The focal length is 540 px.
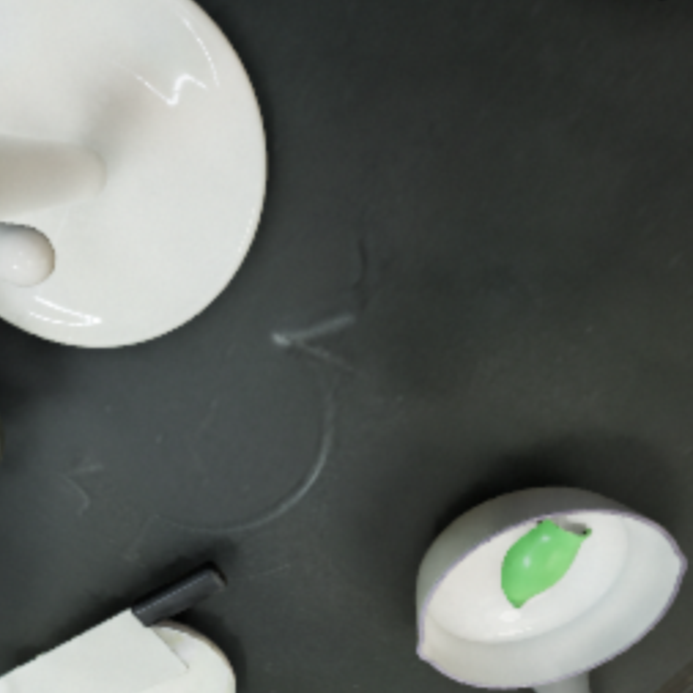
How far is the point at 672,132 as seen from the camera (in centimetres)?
25.3

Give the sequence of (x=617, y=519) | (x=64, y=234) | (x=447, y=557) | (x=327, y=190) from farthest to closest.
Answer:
(x=617, y=519), (x=447, y=557), (x=327, y=190), (x=64, y=234)

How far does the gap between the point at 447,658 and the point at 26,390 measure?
0.248 m

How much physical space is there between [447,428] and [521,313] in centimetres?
6.0

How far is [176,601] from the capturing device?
0.816 ft

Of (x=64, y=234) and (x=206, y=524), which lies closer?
(x=64, y=234)

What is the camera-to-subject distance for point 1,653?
26.1 centimetres

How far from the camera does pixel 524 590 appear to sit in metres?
0.299

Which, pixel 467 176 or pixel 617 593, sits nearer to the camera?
pixel 467 176

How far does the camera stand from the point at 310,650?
0.301 metres

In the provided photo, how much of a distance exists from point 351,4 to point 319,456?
18.3 cm

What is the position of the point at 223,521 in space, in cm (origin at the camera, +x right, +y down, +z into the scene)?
(-6.5, 9.1, 26.4)

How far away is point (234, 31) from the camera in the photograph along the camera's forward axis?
204 mm

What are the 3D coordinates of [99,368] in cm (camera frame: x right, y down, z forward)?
(-11.3, 1.0, 22.7)

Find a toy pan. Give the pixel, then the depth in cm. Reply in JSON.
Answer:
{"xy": [590, 625], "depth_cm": 31.0}

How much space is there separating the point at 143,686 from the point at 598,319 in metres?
0.290

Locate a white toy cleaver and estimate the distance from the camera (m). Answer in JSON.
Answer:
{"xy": [138, 656], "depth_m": 0.259}

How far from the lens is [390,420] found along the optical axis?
0.873 ft

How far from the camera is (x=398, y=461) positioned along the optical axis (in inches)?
10.79
